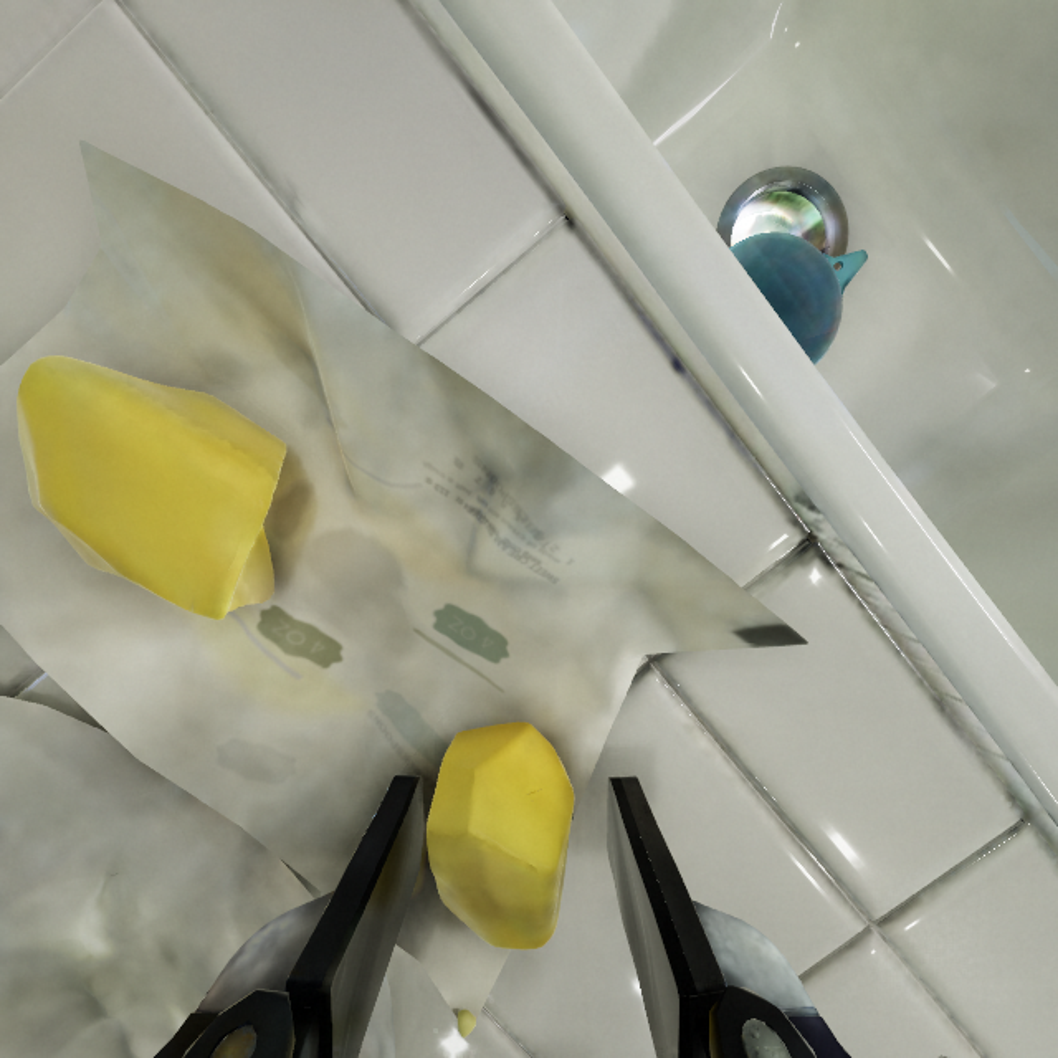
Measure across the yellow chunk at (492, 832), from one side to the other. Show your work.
Actual size: about 3.1 cm
Opposite edges: (426, 824), (568, 842)
Size in pixels = sqrt((568 - 426)^2 + (842 - 824)^2) = 143 px
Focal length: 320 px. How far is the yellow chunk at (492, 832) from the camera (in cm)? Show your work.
Distance from the camera = focal length * actual size / size in pixels = 320 * 3.1 / 143 = 6.9 cm
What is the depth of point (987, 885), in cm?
9.9
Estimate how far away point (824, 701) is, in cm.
9.4
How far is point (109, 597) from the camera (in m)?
0.081
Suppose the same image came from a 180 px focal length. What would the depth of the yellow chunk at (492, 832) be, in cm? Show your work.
Distance from the camera = focal length * actual size / size in pixels = 180 * 3.1 / 143 = 3.9 cm
